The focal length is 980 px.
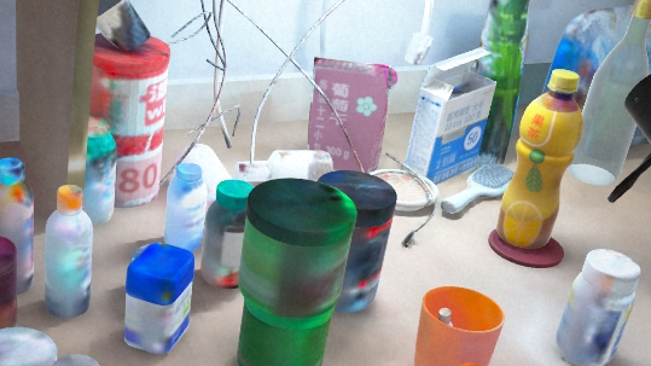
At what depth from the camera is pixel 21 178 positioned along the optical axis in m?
0.900

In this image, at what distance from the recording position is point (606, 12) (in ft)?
4.605

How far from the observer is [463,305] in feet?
2.987

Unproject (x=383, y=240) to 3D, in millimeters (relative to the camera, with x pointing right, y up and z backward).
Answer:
(58, -58, -981)

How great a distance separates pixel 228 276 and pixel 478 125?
1.556ft

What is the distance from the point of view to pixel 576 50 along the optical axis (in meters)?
1.400

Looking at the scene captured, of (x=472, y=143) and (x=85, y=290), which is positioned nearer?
(x=85, y=290)

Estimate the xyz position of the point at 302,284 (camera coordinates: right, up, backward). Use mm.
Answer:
(-19, -85, -826)

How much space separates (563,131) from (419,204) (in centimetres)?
20.4

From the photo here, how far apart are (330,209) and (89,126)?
0.330m

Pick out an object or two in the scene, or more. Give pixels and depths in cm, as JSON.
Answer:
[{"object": "maroon round coaster", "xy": [505, 249], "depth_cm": 116.4}, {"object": "white blue box", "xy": [458, 88], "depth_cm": 132.6}, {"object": "blue white container", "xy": [139, 332], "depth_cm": 89.0}]

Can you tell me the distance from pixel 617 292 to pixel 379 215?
236mm

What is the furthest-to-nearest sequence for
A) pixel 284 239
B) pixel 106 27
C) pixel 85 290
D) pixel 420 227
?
pixel 420 227
pixel 106 27
pixel 85 290
pixel 284 239

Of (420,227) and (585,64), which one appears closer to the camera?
(420,227)

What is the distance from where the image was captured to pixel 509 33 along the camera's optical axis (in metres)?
1.312

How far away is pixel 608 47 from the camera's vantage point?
1413mm

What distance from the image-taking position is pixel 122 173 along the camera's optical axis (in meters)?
1.107

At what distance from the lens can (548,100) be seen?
1.102 metres
